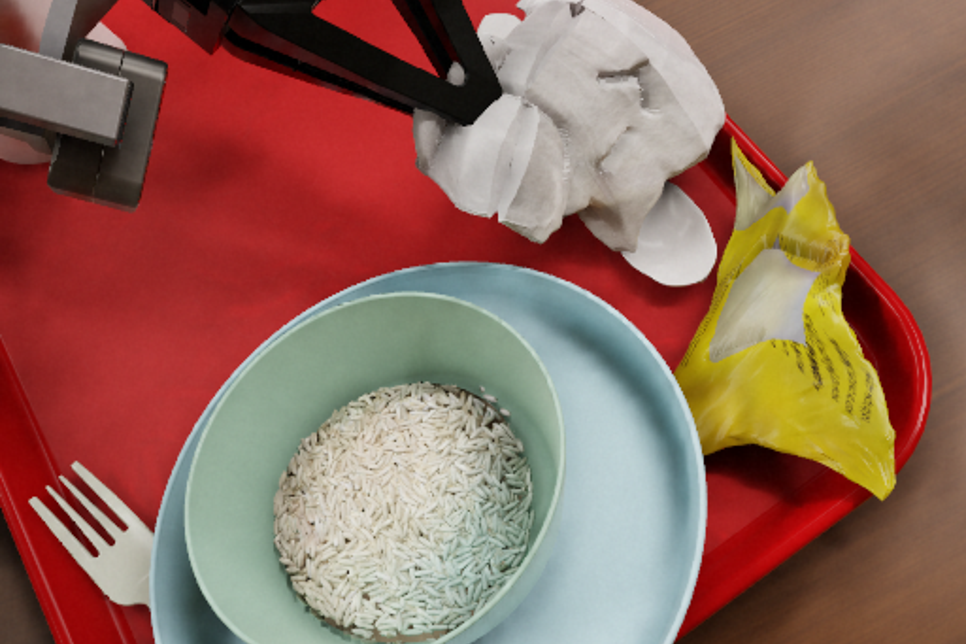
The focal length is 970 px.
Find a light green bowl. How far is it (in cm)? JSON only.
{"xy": [249, 476], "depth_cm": 31.9}
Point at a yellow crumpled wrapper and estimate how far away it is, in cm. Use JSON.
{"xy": [753, 340], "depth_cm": 32.4}
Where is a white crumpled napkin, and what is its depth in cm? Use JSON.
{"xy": [587, 144], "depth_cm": 32.6}
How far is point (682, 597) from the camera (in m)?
0.286
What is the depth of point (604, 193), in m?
0.340
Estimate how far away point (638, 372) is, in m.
0.334
